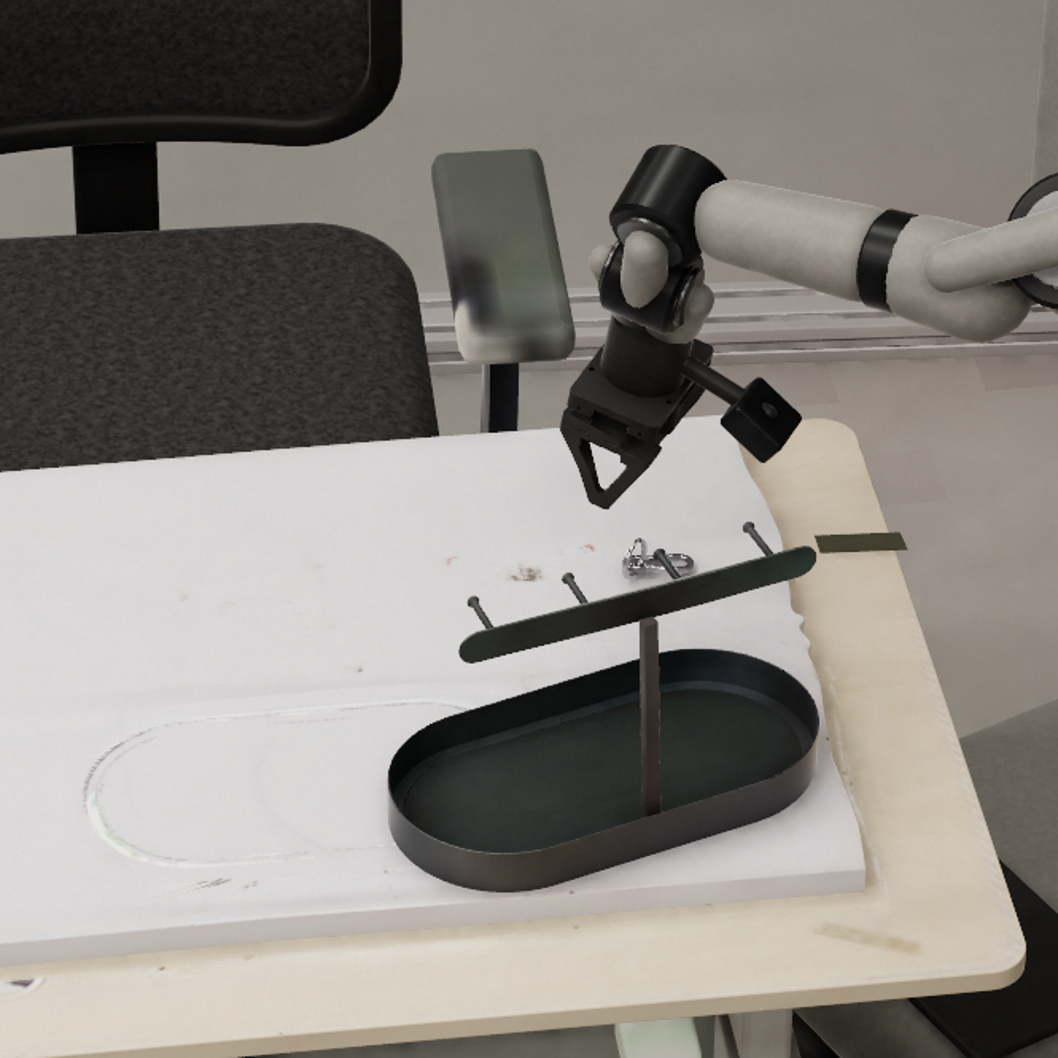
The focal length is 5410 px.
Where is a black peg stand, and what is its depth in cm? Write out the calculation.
Location: (653, 783)
Opposite edges: (388, 774), (782, 668)
Apparent size = √((782 - 388)² + (774 - 668)²) = 408 px
True size ≈ 27.8 cm
Depth = focal length · true size / apparent size = 5410 · 27.8 / 408 = 368.6 cm
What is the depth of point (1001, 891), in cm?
348.9
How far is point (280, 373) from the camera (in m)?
4.271
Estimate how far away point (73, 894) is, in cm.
347.4
